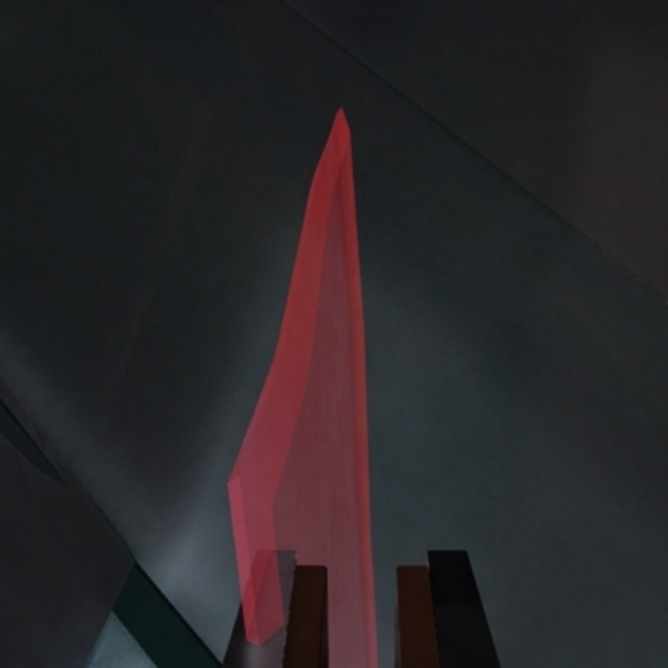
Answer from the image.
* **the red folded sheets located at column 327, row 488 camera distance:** 16.9 cm
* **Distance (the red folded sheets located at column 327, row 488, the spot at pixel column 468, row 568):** 8.1 cm
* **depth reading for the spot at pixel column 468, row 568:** 8.9 cm
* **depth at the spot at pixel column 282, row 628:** 8.1 cm
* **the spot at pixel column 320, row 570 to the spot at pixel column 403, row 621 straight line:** 1.1 cm
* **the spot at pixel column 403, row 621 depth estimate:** 8.3 cm
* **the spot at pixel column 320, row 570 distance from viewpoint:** 9.1 cm
